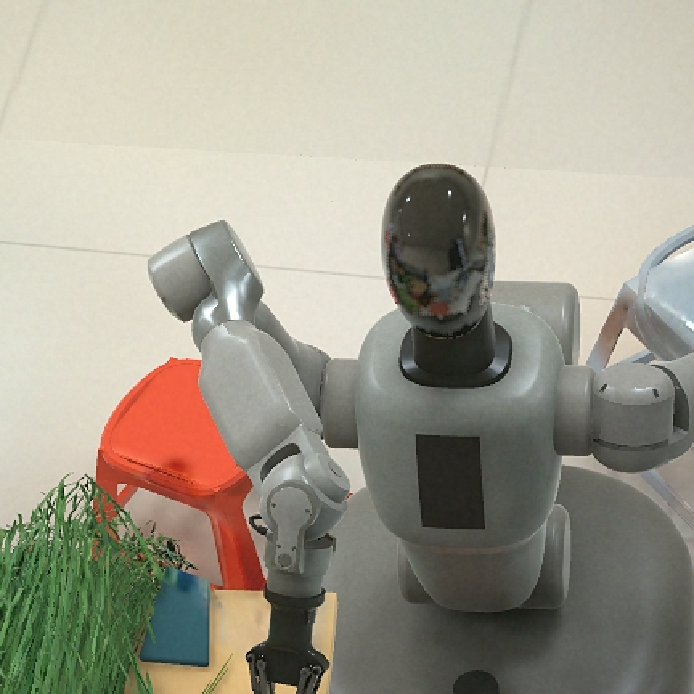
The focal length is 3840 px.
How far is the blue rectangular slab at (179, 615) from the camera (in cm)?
459.4
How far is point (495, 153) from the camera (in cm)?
609.2
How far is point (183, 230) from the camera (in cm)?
604.8
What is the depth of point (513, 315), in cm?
474.5
